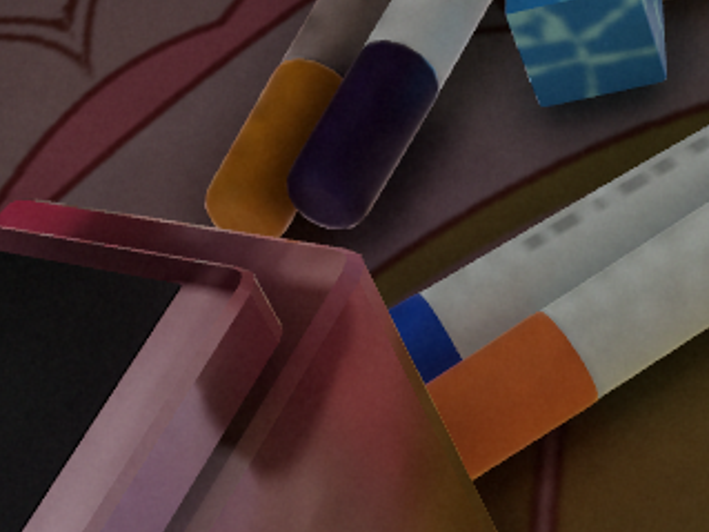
Checking: how far is the surface at 63,504 from my camera right now? 194 millimetres from the camera.
Checking: how far is the orange capped marker at 596,323 from my camera right now? 268 millimetres from the camera.
Checking: how far is the dark purple capped marker at 392,81 from my camera right now? 316 millimetres from the camera.
